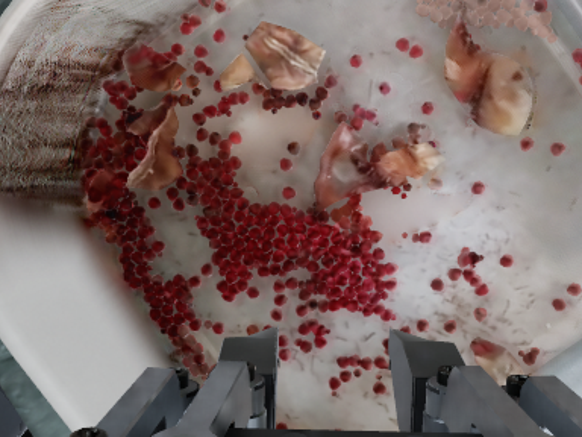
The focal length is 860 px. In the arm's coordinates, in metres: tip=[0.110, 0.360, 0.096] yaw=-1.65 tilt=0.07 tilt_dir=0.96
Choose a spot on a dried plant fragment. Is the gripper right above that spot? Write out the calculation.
Dried plant fragment: pixel (355, 178)
Going straight down, the gripper lands at: (337, 280)
Error right in the image ≈ 0.005 m
Error up in the image ≈ 0.037 m
Image right, in the arm's axes = (cos(yaw), sin(yaw)) = (cos(-1.65), sin(-1.65)) = (-0.079, -0.997)
Image up, in the arm's axes = (-sin(yaw), cos(yaw)) = (0.997, -0.079)
Move = error right × image right + error up × image up = 0.005 × (-0.079, -0.997) + 0.037 × (0.997, -0.079) = (0.036, -0.008) m
New position = tip + move = (0.110, 0.360) + (0.036, -0.008) = (0.146, 0.352) m
Length of the move = √(0.036² + (-0.008)²) = 0.037 m
Lined up (within 0.02 m)? 0.037 ≥ 0.02, so no
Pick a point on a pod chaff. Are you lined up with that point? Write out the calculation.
Pod chaff: pixel (164, 117)
Going straight down, the gripper lands at: (337, 280)
Error right in the image ≈ -0.062 m
Error up in the image ≈ 0.056 m
Image right, in the arm's axes = (cos(yaw), sin(yaw)) = (cos(-1.65), sin(-1.65)) = (-0.079, -0.997)
Image up, in the arm's axes = (-sin(yaw), cos(yaw)) = (0.997, -0.079)
Move = error right × image right + error up × image up = -0.062 × (-0.079, -0.997) + 0.056 × (0.997, -0.079) = (0.061, 0.057) m
New position = tip + move = (0.110, 0.360) + (0.061, 0.057) = (0.171, 0.417) m
Length of the move = √(0.061² + 0.057²) = 0.083 m
Lined up (within 0.02 m)? 0.083 ≥ 0.02, so no
